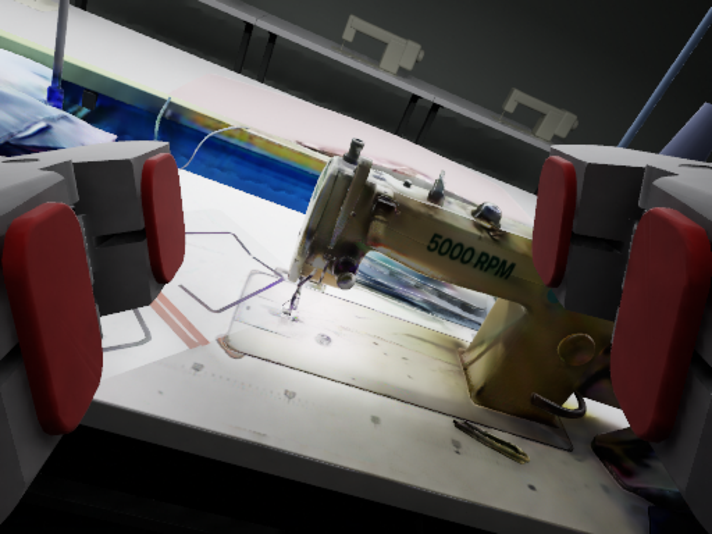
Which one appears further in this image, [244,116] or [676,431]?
[244,116]

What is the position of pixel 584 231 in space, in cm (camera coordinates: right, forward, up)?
(5.0, 10.9, 0.8)

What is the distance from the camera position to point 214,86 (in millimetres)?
1414

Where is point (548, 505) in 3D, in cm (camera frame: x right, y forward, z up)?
(21.5, 55.2, -26.6)

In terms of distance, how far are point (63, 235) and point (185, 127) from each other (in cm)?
123.2

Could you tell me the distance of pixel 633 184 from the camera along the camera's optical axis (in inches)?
3.96

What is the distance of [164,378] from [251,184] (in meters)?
0.81

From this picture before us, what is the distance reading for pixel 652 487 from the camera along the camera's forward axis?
612 mm

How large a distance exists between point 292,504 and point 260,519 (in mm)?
95

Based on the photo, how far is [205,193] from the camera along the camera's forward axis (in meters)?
0.85

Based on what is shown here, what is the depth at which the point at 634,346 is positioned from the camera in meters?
0.07

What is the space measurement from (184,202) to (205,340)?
1.069ft

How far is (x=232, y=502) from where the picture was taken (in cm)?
120.3

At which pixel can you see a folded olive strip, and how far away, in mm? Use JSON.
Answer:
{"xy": [519, 454], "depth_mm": 600}

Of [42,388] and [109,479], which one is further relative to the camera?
[109,479]

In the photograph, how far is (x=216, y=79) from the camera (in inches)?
59.41

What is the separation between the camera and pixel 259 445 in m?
0.47

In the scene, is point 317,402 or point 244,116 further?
point 244,116
